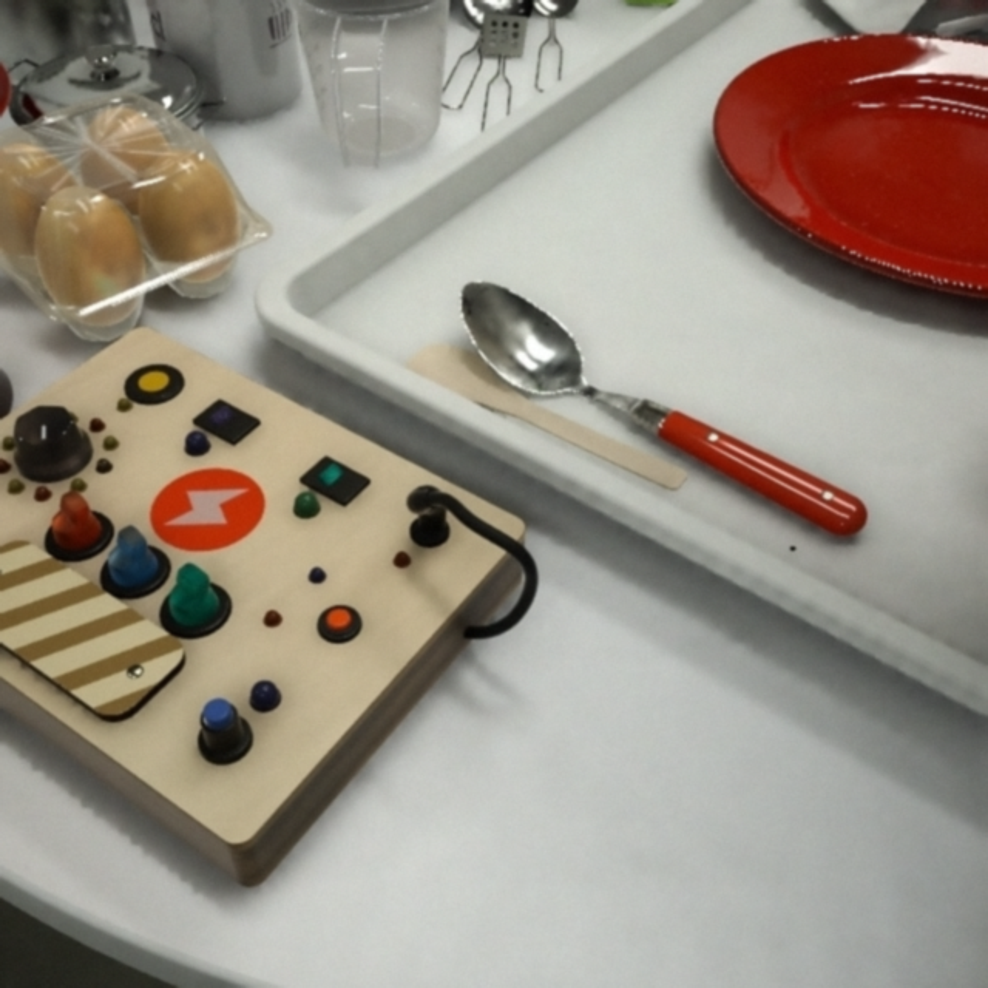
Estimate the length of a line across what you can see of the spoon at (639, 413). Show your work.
True size: about 18.6 cm
Edges: (460, 305), (845, 537)
Size in pixels = sqrt((845 - 460)^2 + (537 - 305)^2) = 449 px
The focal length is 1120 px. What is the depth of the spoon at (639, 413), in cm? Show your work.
Depth = focal length * true size / size in pixels = 1120 * 18.6 / 449 = 46.4 cm
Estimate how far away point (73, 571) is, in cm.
37.2
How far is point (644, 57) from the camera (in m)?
0.663
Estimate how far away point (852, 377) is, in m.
0.490
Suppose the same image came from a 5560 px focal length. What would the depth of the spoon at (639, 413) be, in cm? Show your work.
Depth = focal length * true size / size in pixels = 5560 * 18.6 / 449 = 230.3 cm
